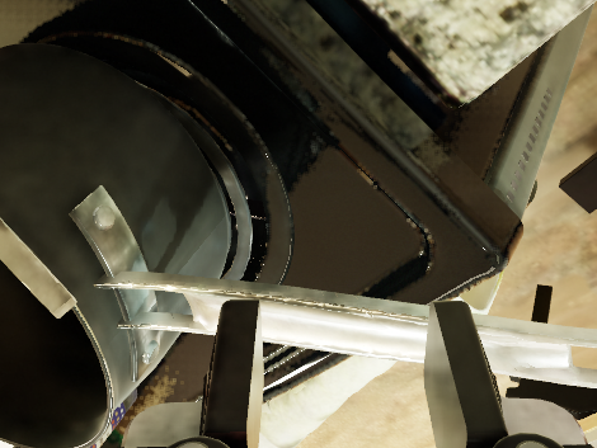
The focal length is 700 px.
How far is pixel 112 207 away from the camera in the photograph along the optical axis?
28.0 cm

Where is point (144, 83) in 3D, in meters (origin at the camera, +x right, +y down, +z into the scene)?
(-0.083, -0.076, 0.383)

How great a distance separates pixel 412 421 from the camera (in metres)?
1.85

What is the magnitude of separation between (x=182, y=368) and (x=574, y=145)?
3.199 feet

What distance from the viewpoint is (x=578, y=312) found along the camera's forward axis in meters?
1.44

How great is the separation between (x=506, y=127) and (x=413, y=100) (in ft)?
0.24

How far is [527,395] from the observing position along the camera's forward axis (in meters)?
0.66

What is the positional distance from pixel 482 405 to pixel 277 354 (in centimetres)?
32.8

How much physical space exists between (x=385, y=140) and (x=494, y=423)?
8.39 inches

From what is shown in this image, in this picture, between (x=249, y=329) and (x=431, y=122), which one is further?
(x=431, y=122)

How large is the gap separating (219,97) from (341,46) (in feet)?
0.20

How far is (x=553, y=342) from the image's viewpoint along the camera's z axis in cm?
19.0

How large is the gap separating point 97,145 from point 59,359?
0.524 ft

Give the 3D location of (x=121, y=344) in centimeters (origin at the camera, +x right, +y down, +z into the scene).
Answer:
(-7.3, 5.0, 29.0)

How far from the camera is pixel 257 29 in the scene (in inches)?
11.66

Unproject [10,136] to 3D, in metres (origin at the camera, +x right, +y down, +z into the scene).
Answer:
(-0.113, -0.034, 0.279)

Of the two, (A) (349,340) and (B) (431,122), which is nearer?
(A) (349,340)

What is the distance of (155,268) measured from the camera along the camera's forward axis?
0.30 metres

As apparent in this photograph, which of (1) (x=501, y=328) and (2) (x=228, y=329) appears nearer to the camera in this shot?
(2) (x=228, y=329)

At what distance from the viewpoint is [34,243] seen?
0.26 m

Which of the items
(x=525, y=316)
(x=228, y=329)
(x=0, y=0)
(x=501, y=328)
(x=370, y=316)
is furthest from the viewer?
(x=525, y=316)

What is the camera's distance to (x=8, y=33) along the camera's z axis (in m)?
0.37

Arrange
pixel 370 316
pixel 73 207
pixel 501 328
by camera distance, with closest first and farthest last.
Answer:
pixel 501 328 < pixel 370 316 < pixel 73 207
